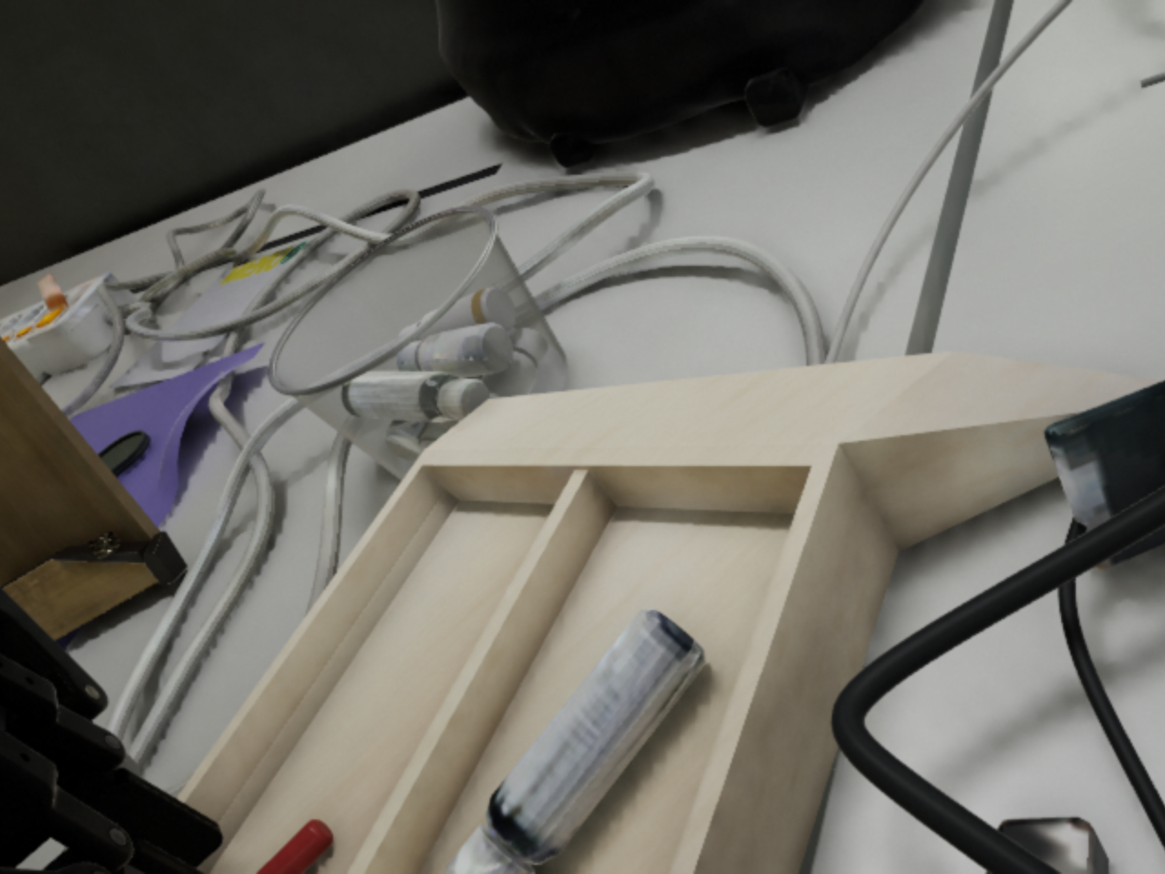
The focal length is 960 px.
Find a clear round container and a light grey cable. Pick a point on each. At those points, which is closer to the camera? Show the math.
Clear round container: pixel (435, 255), depth ≈ 45.0 cm
Light grey cable: pixel (110, 301), depth ≈ 76.2 cm
Depths: 45.0 < 76.2
Closer to the camera: clear round container
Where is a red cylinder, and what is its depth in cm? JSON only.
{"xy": [308, 851], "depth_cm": 27.3}
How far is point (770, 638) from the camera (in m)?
0.219
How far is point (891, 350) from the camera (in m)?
0.337
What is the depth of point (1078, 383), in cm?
25.4
